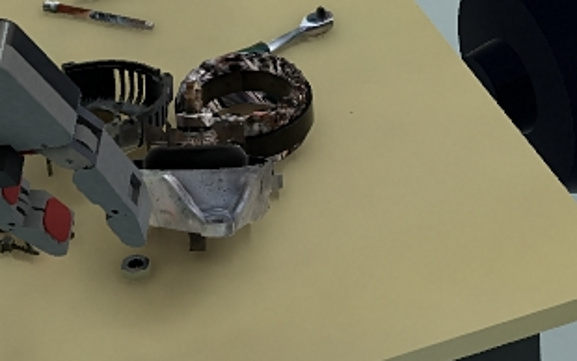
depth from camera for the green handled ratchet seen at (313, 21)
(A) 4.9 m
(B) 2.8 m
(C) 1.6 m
B
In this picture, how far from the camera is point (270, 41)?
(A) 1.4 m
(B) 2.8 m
B
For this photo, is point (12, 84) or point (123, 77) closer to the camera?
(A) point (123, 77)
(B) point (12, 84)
B
